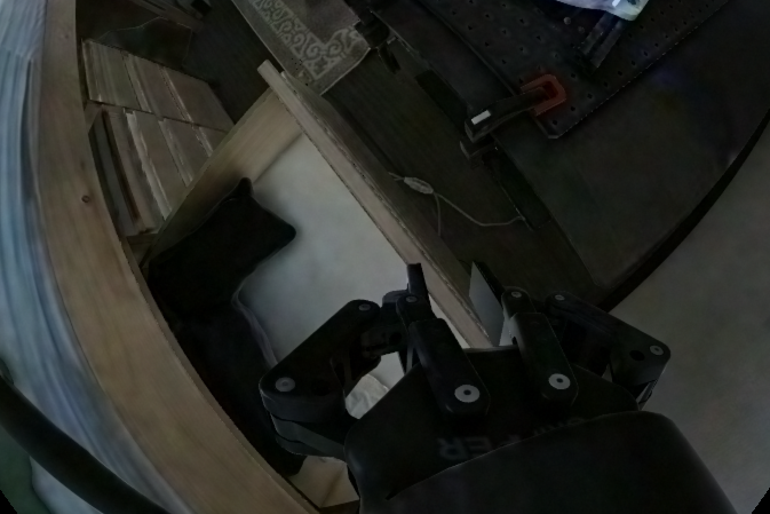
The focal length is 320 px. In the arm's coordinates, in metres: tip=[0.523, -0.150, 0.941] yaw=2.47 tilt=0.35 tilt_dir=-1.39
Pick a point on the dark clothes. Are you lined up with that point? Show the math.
Dark clothes: at (260, 236)
Going straight down, the gripper lands at: (468, 219)
Error right in the picture ~ -0.310 m
Error up in the picture ~ -0.004 m
Picture right, in the arm's axes = (cos(yaw), sin(yaw)) = (cos(2.47), sin(2.47)) = (-0.783, 0.622)
Picture up, in the arm's axes = (-sin(yaw), cos(yaw)) = (-0.622, -0.783)
Move = error right * picture right + error up * picture up = -0.310 * (-0.783, 0.622) + (-0.004) * (-0.622, -0.783) = (0.245, -0.190) m
Goal = tip + move = (0.523, -0.150) + (0.245, -0.190) = (0.768, -0.340) m
Length of the move = sqrt(0.245**2 + (-0.190)**2) = 0.310 m
Lined up (within 0.02 m)? 0.310 >= 0.02, so no
